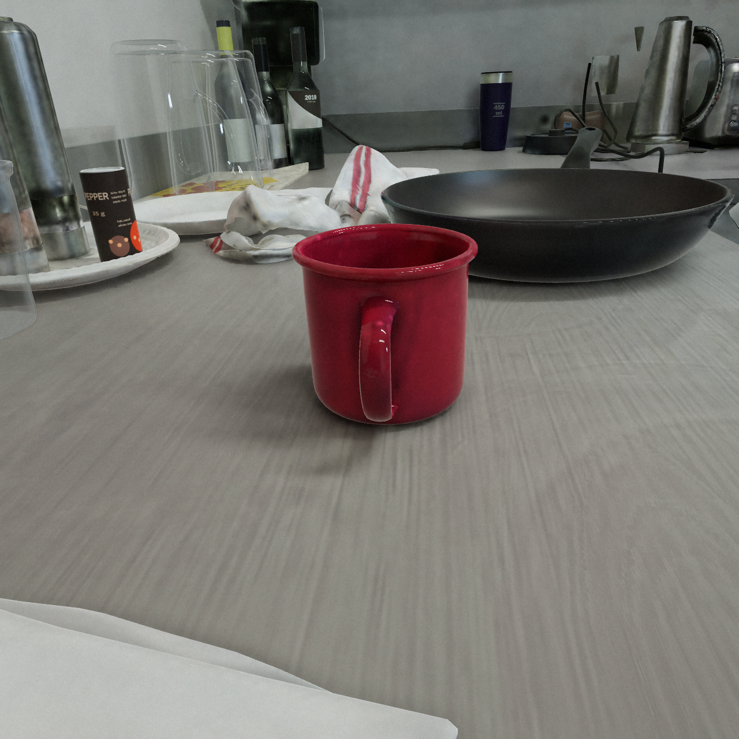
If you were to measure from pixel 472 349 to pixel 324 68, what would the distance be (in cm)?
139.9

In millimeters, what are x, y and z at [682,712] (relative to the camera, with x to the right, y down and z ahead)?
(81, 89, 150)

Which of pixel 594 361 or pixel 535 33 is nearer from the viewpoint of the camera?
pixel 594 361

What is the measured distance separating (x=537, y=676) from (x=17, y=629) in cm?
13.2

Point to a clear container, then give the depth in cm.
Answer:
(148, 116), 78.5 cm

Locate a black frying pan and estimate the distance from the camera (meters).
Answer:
(619,216), 0.638 meters

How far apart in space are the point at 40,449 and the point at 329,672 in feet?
0.628

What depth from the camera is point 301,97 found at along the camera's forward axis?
118.7 centimetres

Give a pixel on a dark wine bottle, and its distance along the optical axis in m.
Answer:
(296, 94), 1.186 m

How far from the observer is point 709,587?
0.187 metres

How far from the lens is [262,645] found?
0.570 ft

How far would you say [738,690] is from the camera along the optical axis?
155 mm

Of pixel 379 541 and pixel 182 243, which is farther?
pixel 182 243

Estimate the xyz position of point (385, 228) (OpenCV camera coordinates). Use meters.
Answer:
(0.009, -0.077, 0.319)

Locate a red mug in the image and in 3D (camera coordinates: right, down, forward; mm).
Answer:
[394,320], at (11, -21, 255)

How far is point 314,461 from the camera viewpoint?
26.0cm

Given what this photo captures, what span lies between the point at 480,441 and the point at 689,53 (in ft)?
4.387

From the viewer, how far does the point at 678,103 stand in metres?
1.246

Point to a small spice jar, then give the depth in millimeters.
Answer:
(105, 215), 543 millimeters

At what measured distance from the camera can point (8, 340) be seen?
40.9cm

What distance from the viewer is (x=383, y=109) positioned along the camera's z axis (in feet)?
5.073

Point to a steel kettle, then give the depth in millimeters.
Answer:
[661,123], 1258 millimeters

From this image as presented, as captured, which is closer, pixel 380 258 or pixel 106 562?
pixel 106 562
